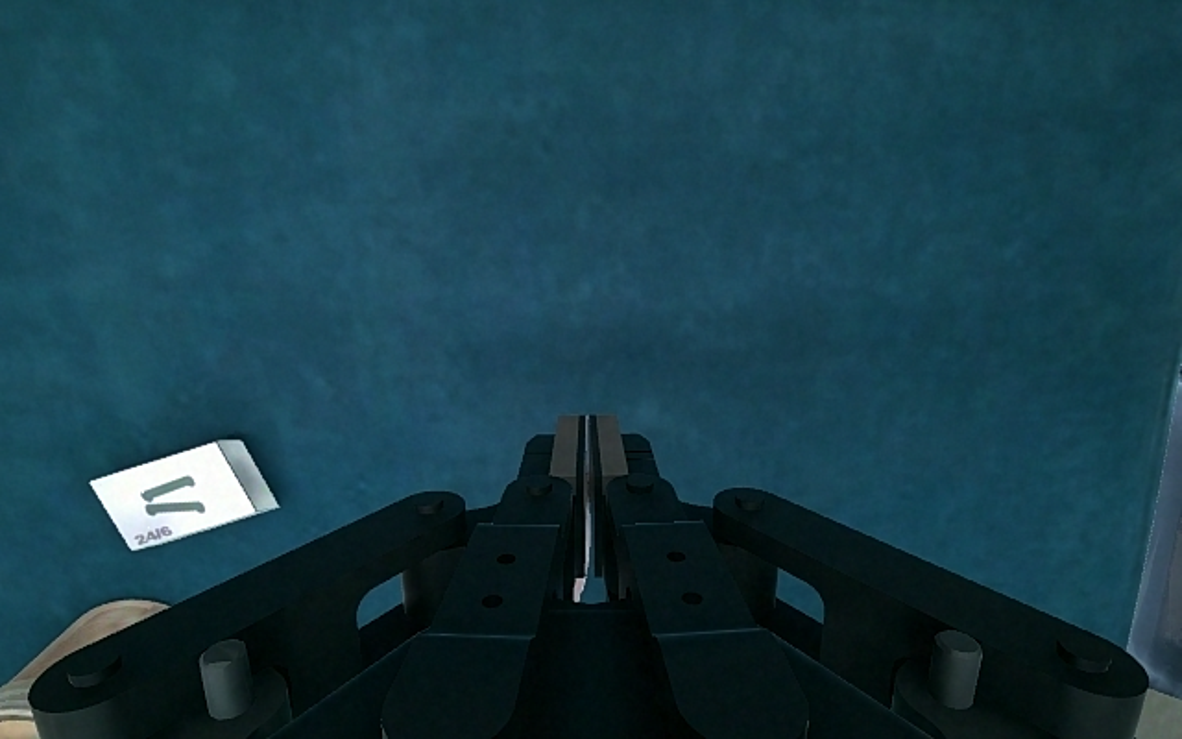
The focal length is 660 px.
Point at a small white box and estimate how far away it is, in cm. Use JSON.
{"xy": [157, 507], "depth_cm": 26.9}
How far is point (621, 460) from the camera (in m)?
0.13
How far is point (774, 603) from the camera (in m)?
0.11
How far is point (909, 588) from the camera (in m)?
0.09
